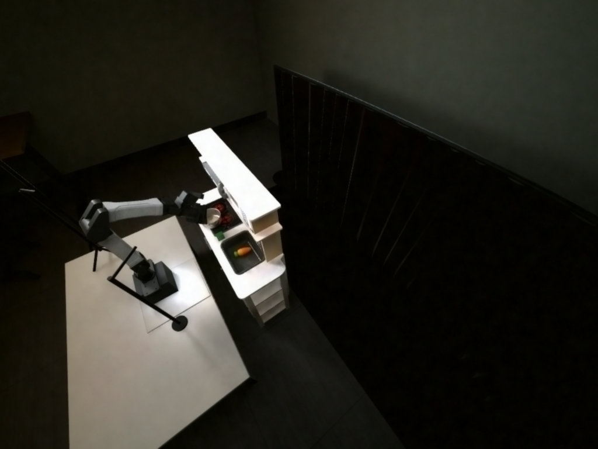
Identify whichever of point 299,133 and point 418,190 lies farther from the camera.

Point 299,133

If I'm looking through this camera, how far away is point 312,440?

111cm

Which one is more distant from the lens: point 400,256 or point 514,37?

Point 400,256

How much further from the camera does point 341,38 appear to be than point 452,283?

44cm

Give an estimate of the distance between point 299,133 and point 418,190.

103cm

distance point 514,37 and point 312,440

211cm

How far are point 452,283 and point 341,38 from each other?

188cm

